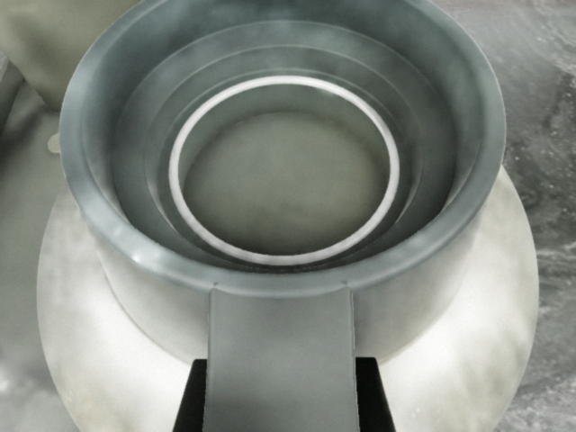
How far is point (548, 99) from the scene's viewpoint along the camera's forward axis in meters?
0.346

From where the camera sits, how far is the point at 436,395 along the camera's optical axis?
0.340 feet

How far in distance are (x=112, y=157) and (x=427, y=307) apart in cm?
7.5

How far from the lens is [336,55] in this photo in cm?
11.9

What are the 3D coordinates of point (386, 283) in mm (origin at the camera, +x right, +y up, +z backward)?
(16, -11, -72)

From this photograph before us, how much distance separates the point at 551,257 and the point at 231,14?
26.5 centimetres

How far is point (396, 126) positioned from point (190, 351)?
0.242 feet

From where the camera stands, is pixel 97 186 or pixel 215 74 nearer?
pixel 97 186

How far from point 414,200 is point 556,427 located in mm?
227

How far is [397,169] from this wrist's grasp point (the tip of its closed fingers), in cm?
5.8

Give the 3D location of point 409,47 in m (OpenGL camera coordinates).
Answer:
(0.030, 0.041, -0.110)

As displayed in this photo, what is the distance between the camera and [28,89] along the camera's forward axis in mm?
341

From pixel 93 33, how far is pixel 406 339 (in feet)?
0.824

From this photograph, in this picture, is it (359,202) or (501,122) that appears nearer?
(501,122)

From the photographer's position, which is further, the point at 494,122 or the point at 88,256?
the point at 88,256

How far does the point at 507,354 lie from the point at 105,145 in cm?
10.9

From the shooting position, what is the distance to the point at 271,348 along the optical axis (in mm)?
68

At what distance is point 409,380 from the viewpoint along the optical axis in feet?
0.335

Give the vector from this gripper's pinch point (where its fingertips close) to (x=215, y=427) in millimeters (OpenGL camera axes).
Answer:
(-10, 8, 28)

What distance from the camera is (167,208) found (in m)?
0.105

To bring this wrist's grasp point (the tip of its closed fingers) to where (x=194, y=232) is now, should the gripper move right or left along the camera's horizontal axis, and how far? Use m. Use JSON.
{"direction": "left", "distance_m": 0.020}

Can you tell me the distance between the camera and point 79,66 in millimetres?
94

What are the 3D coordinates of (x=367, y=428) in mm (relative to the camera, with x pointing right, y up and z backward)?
(12, -33, -70)

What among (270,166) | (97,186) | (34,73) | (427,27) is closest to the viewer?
(97,186)

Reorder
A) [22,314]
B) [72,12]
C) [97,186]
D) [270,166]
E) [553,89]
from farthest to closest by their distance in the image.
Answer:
[553,89] > [22,314] > [72,12] > [270,166] > [97,186]

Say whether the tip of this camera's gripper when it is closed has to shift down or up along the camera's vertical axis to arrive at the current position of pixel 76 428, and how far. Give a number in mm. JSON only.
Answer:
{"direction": "down", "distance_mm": 77}

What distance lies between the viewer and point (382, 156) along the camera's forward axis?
0.124m
